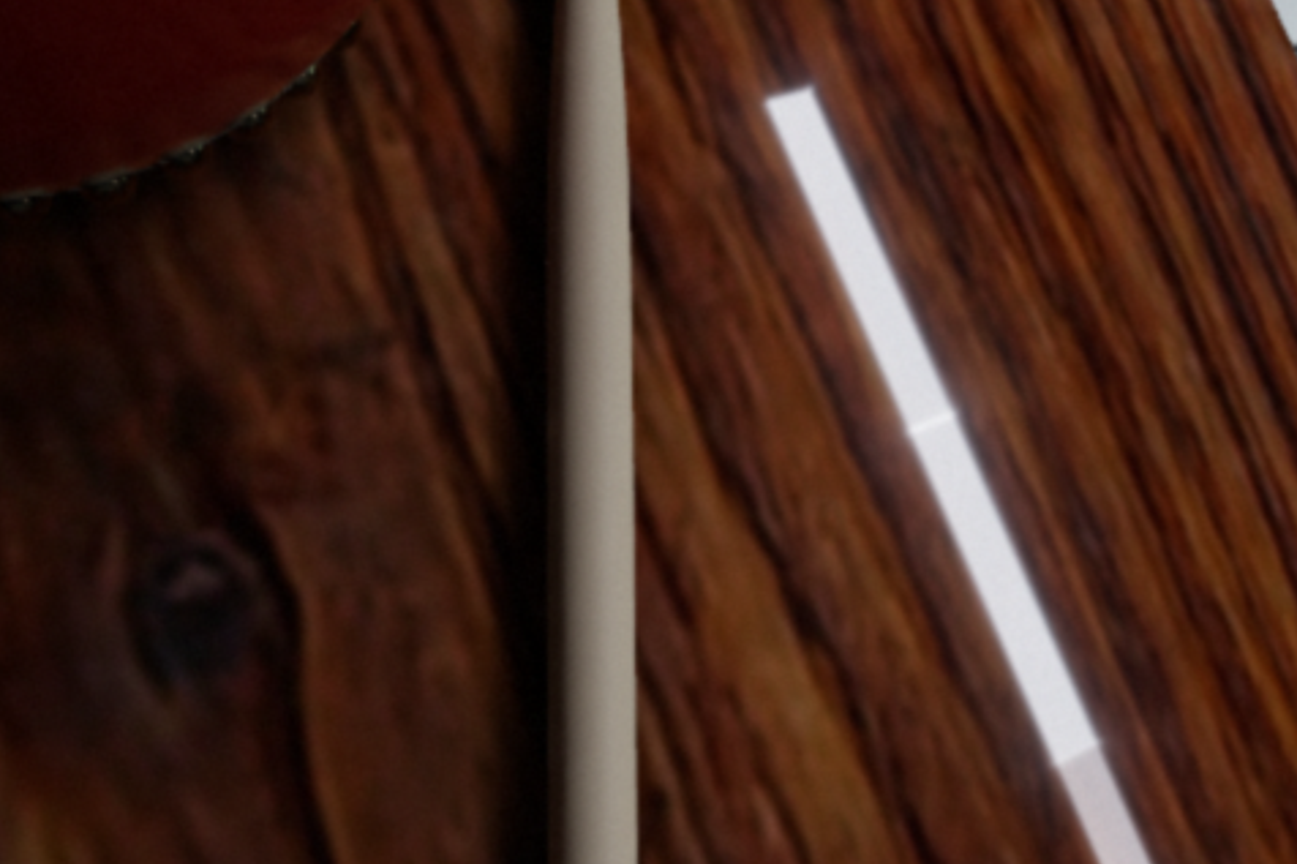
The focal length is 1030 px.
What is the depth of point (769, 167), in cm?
21.0
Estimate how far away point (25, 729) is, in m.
0.158
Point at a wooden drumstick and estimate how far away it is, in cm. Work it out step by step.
Pixel: (595, 453)
Endpoints: (548, 553), (634, 552)
Apparent size = √((634 − 548)² + (553 − 552)²) = 86 px
True size ≈ 1.4 cm
Depth = focal length × true size / apparent size = 1030 × 1.4 / 86 = 16.8 cm
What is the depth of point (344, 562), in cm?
17.5
